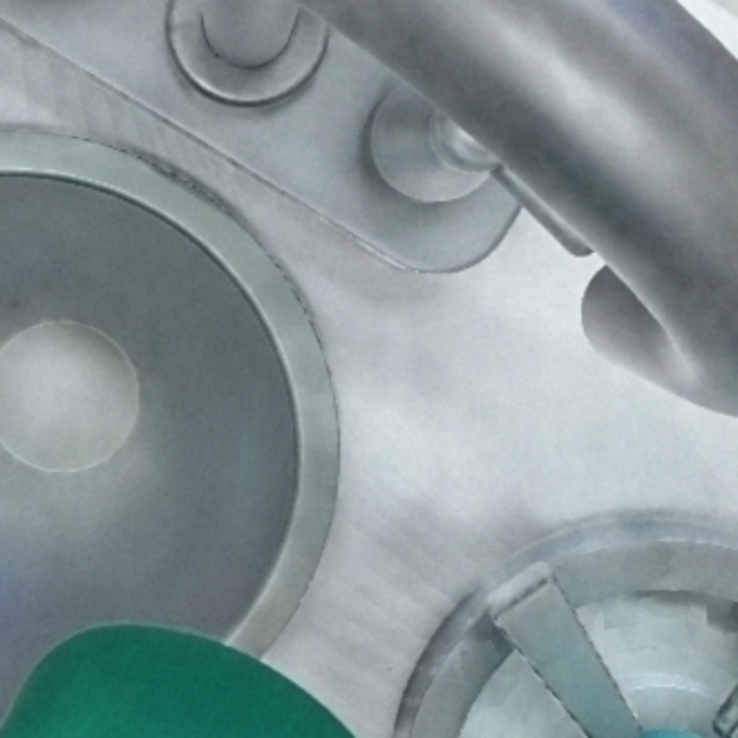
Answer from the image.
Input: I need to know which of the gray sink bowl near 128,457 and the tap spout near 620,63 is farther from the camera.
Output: the gray sink bowl
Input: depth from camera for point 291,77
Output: 0.204 m
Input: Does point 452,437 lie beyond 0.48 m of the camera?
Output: no
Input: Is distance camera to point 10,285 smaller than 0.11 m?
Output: no
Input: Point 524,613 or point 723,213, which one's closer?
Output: point 723,213
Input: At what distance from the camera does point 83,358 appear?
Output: 0.292 m
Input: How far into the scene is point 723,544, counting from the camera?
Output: 0.254 m
